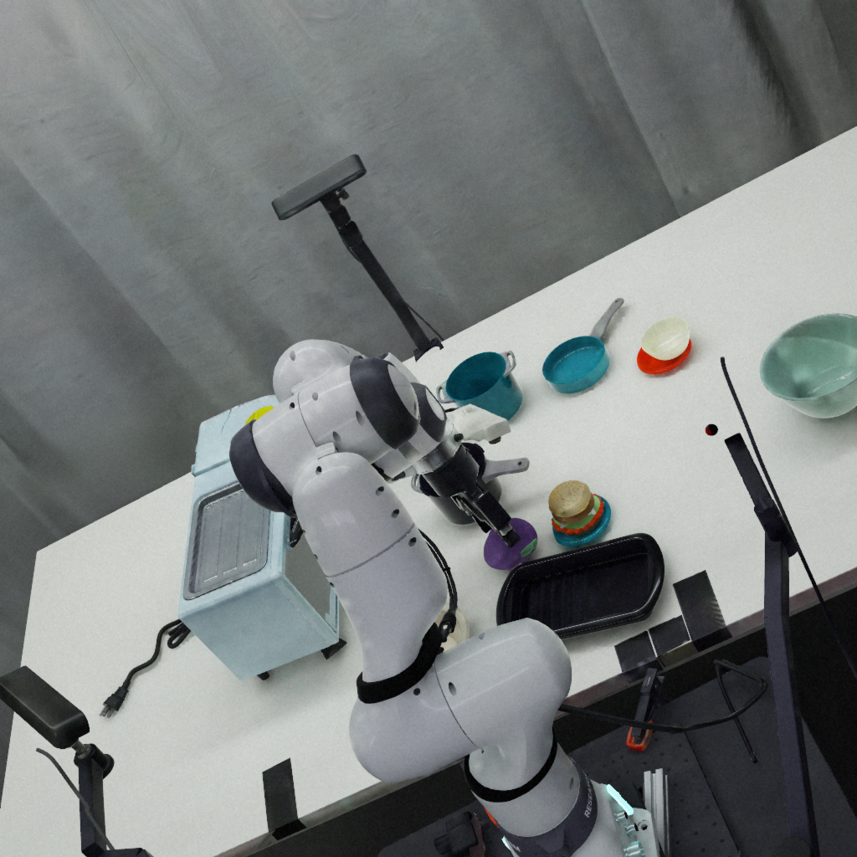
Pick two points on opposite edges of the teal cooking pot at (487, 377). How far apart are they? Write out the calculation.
Actual span: about 12.2 cm
Endpoints: (452, 371), (521, 388)
Span in the image = sqrt((521 - 452)^2 + (388 - 371)^2) = 71 px
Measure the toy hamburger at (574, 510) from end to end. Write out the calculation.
Actual span: about 8.3 cm
Endpoints: (553, 489), (592, 528)
Span in the image = sqrt((592 - 553)^2 + (528 - 489)^2) = 55 px
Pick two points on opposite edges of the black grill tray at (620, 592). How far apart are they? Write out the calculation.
Actual span: about 25.6 cm
Endpoints: (496, 613), (664, 571)
Span in the image = sqrt((664 - 496)^2 + (613 - 571)^2) = 173 px
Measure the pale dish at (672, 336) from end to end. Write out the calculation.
Actual span: about 8.3 cm
Endpoints: (650, 355), (685, 320)
Span in the image = sqrt((685 - 650)^2 + (355 - 320)^2) = 49 px
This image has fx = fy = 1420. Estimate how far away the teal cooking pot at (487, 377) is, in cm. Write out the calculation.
Depth = focal length * actual span / span in the image = 1420 * 12.2 / 71 = 244.0 cm
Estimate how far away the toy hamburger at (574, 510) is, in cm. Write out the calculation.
Depth = focal length * actual span / span in the image = 1420 * 8.3 / 55 = 214.3 cm
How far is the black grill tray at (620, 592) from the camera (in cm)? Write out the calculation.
Depth = focal length * actual span / span in the image = 1420 * 25.6 / 173 = 210.1 cm
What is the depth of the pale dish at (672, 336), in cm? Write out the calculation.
Depth = focal length * actual span / span in the image = 1420 * 8.3 / 49 = 240.5 cm
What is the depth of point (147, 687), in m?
2.374
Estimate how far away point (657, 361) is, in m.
2.307
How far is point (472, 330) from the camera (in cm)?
262.8
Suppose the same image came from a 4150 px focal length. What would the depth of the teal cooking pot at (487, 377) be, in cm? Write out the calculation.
Depth = focal length * actual span / span in the image = 4150 * 12.2 / 71 = 713.1 cm
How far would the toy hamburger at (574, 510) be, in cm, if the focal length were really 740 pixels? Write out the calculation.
Depth = focal length * actual span / span in the image = 740 * 8.3 / 55 = 111.7 cm
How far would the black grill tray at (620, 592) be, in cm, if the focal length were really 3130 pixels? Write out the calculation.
Depth = focal length * actual span / span in the image = 3130 * 25.6 / 173 = 463.2 cm
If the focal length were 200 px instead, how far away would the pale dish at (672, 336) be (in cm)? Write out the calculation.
Depth = focal length * actual span / span in the image = 200 * 8.3 / 49 = 33.9 cm
